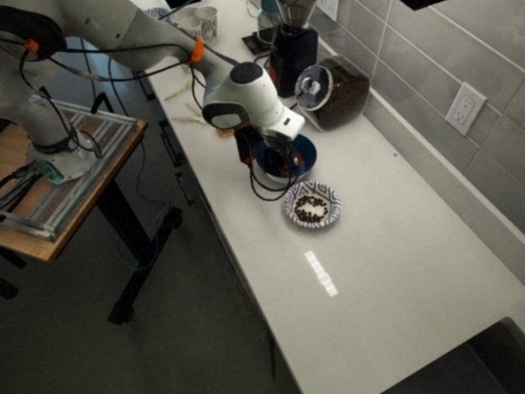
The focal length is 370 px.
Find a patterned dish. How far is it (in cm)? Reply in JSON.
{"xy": [301, 189], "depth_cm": 102.3}
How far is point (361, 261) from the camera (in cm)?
91.9
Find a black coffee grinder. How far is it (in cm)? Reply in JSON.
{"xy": [292, 47], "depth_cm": 112.8}
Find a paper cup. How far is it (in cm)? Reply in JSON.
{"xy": [208, 22], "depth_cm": 139.6}
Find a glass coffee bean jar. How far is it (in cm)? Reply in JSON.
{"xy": [348, 100], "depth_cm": 108.0}
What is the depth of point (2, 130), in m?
1.358
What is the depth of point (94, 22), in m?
0.635
